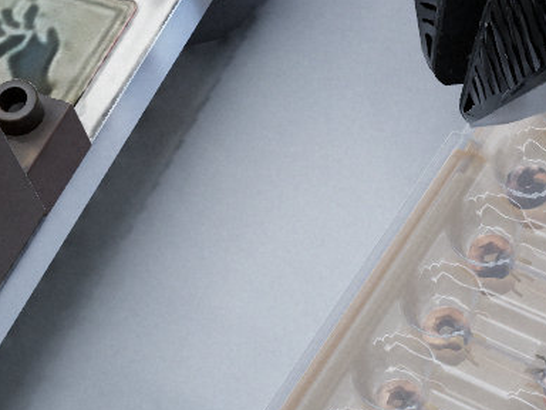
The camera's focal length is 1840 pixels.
What's the straight distance from point column 104, row 312 over to point column 289, row 57? Answer in a sentence. -> The 3D distance between point column 104, row 312 and point column 289, row 57 comes to 7.6 centimeters.
Tell me how far into the scene point column 289, row 57 sits, measured from the camera. Answer in a sentence. -> The distance between the camera and point column 289, row 57 comes out to 42.7 centimeters.
How far is point column 104, row 312 from me, looking through this camera? Answer in a sentence. -> Point column 104, row 312 lies at roughly 39.7 centimeters from the camera.
Would point column 330, row 41 be more than 20 centimeters from the camera in this shot? Write 1 for yes and 0 for no. -> 1
Where along the depth axis is point column 29, row 366, counting from the camera? Answer in a sentence. -> From the viewpoint of this photo, point column 29, row 366 is 39.3 centimeters away.
